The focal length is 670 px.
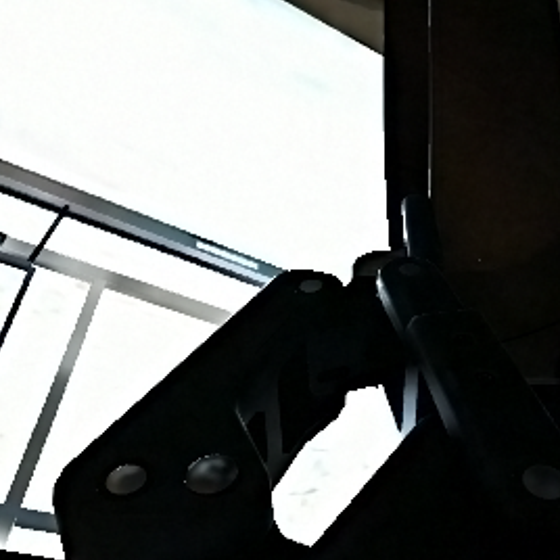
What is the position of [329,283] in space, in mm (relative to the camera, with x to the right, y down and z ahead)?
(9, 0, 121)

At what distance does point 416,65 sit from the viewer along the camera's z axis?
1.069ft

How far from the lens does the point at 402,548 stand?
0.08 metres

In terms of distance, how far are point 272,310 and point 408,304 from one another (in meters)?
0.02

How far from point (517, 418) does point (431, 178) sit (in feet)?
0.29

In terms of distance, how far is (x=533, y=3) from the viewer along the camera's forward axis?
170mm

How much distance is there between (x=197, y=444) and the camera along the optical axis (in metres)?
0.09

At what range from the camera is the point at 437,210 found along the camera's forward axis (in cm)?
15.6

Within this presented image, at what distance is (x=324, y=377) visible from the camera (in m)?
0.12

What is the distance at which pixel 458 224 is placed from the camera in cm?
15.5

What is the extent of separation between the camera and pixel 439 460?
0.281 ft

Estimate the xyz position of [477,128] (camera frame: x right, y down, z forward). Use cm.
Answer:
(4.9, -3.8, 15.8)
